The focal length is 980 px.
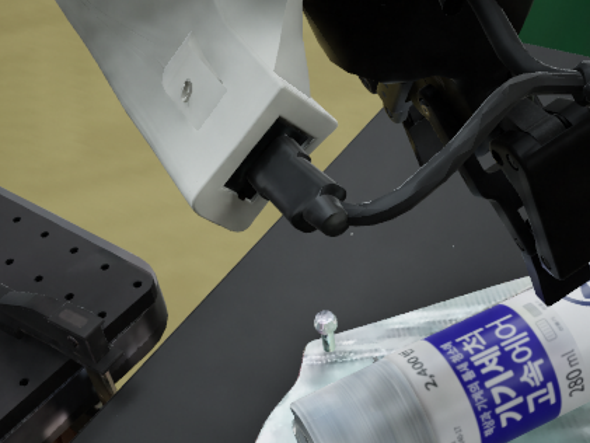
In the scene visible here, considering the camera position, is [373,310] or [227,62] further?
[373,310]

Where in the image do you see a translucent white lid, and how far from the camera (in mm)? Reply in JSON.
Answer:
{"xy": [366, 415], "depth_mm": 423}

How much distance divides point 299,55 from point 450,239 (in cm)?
38.2

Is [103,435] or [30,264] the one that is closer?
[103,435]

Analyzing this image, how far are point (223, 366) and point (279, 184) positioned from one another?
35.2cm

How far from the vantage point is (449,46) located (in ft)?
0.951

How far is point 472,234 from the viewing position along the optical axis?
2.009ft

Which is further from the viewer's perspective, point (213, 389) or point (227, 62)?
point (213, 389)

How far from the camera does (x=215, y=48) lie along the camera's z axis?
0.247 metres

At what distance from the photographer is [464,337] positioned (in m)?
0.445

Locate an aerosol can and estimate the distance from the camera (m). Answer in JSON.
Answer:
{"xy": [470, 410], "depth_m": 0.428}

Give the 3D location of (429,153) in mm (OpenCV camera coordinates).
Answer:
(58, -29, 419)

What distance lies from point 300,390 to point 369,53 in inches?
10.20

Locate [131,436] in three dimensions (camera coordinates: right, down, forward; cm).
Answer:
(-9.0, 11.8, 53.4)

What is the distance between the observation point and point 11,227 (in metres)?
0.658

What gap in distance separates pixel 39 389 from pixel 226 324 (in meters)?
0.114

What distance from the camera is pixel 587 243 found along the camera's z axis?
1.020ft

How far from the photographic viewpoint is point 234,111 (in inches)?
9.18

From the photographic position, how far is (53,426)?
56.6 centimetres
